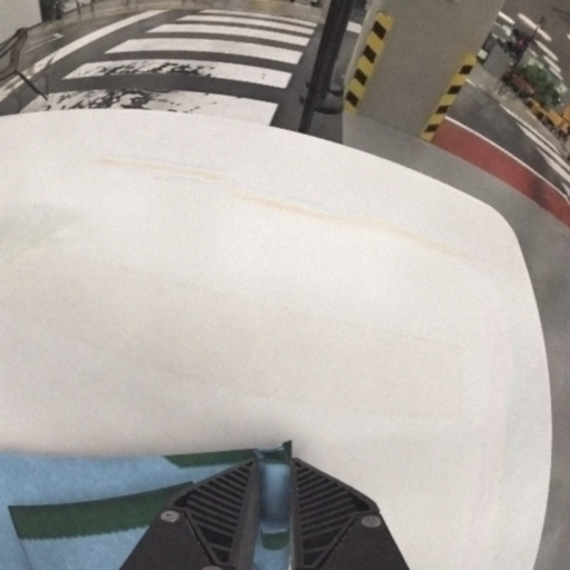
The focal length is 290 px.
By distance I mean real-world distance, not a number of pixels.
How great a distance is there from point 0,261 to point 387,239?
0.915 feet

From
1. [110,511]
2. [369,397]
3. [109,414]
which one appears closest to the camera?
[110,511]

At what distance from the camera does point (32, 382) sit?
10.4 centimetres

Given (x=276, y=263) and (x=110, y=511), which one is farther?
(x=276, y=263)

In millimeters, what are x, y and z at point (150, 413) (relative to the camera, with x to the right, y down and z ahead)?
(-63, 60, 114)

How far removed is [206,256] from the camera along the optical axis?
0.522 ft

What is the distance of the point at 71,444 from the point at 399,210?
26.3 cm

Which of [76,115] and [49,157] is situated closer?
[49,157]

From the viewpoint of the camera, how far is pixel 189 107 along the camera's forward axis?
4.960ft

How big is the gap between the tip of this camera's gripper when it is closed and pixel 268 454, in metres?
0.015

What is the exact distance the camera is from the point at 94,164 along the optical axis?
0.593ft

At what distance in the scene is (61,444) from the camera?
9.5 cm

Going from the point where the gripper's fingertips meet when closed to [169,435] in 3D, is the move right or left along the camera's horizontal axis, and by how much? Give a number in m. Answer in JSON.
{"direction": "left", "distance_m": 0.049}

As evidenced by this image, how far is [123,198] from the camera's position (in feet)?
0.554

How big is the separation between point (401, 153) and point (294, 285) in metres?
1.904

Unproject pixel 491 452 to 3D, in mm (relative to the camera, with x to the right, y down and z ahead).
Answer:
(134, 108, 128)

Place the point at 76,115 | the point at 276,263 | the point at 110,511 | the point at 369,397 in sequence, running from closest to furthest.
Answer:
the point at 110,511 < the point at 369,397 < the point at 276,263 < the point at 76,115

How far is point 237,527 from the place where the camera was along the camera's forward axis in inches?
2.11

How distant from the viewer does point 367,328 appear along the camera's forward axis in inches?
6.12

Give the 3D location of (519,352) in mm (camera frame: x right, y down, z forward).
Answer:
(186, 53, 168)

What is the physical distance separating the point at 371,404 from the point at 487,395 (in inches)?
3.59

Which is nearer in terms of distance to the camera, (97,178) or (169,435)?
(169,435)

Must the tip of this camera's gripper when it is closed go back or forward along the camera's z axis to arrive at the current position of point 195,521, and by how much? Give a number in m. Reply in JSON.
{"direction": "back", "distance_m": 0.042}

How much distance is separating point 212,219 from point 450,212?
0.677 feet

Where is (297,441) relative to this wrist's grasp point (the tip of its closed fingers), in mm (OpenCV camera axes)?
(10, -7, 25)

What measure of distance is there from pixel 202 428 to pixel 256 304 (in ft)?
0.227

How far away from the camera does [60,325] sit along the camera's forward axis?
0.122 meters
